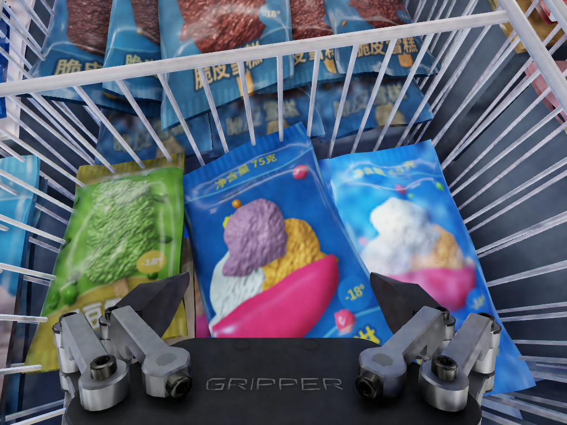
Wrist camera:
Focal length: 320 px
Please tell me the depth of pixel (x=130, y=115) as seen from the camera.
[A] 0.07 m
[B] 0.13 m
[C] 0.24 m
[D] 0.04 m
C

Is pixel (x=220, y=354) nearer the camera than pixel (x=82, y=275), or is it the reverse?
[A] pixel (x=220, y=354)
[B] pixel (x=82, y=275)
A

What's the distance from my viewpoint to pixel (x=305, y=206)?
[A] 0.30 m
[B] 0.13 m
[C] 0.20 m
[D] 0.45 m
C

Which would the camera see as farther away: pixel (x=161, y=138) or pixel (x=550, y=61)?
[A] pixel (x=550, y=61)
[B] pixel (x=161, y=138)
B

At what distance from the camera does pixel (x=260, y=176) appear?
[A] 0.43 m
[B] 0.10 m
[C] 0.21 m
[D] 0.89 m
C

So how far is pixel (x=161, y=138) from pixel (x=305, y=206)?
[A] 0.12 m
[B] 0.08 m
A

